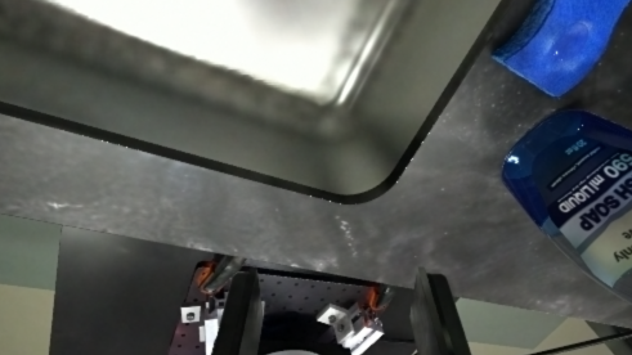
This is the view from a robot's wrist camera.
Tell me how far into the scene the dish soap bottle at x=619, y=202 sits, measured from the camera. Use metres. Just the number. 0.269
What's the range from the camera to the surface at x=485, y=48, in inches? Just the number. 11.4
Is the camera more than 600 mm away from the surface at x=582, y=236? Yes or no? No
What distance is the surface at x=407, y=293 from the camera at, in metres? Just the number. 0.641
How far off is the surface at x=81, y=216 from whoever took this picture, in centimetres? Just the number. 31.1
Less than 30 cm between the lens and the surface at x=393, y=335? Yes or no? No
